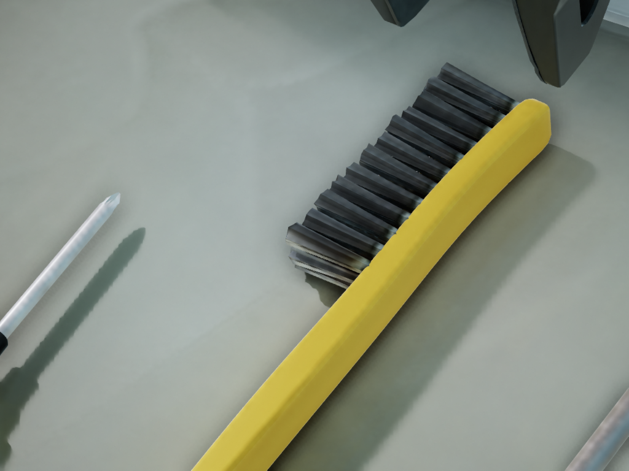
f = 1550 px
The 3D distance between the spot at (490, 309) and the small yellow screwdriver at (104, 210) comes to 10.2 cm.
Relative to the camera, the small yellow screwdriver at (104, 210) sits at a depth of 39.8 cm.
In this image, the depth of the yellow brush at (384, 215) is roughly 37.7 cm.
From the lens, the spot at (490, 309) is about 37.5 cm away.
